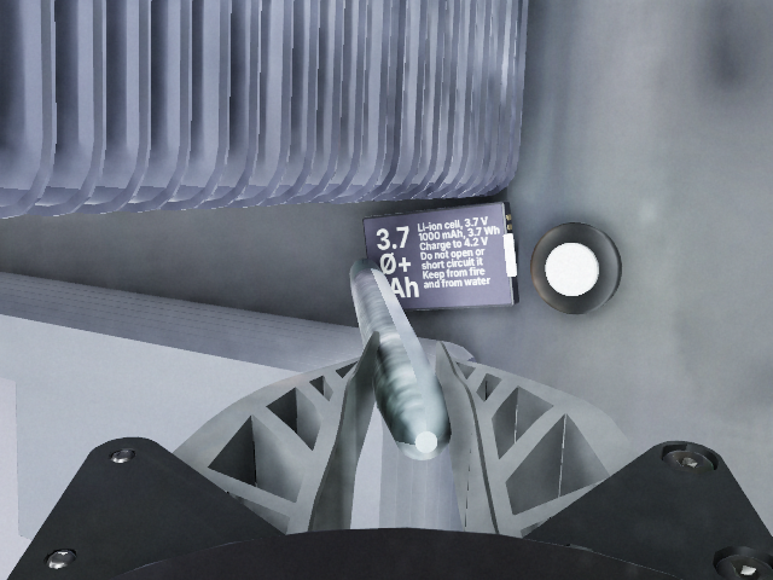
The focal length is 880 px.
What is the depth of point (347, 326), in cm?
30.6
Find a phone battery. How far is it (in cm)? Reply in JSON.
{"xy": [463, 260], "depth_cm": 27.7}
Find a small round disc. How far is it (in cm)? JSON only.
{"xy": [564, 282], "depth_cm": 26.0}
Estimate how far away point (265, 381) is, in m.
0.248
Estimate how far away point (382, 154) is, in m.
0.199
